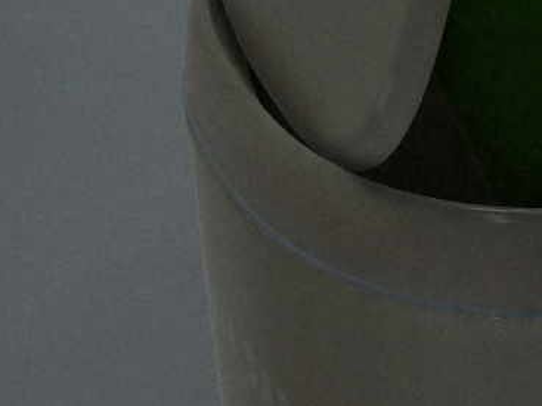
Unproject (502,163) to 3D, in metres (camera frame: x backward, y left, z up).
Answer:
(-0.580, -0.036, 0.006)

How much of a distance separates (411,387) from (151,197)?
0.29m

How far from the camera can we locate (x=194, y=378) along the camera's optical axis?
76.6 centimetres

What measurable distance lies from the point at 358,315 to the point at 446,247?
0.02 metres

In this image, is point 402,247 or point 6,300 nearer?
point 402,247

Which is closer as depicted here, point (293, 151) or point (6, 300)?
point (293, 151)

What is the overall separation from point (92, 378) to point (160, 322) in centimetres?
2.5

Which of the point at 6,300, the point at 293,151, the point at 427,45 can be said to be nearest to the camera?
the point at 427,45

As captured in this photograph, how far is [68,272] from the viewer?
0.81m

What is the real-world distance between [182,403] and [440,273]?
0.733 ft

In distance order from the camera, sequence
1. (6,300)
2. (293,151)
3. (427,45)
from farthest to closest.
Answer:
(6,300) → (293,151) → (427,45)

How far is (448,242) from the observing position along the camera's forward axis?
21.20 inches

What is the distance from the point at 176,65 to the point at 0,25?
0.05 meters

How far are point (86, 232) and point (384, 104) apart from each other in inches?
11.66

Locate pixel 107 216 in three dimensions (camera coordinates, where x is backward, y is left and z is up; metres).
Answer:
(-0.827, 0.036, -0.003)

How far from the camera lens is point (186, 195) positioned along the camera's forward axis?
0.83 meters

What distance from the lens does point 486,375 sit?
1.793 ft

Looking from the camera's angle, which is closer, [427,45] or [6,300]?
[427,45]

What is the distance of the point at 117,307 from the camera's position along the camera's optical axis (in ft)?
2.60

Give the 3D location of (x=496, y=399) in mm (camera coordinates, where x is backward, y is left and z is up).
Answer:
(-548, -33, -28)

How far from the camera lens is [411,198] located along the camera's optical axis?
21.29 inches

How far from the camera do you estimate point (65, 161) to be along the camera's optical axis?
85.0 centimetres

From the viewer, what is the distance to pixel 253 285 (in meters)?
0.58
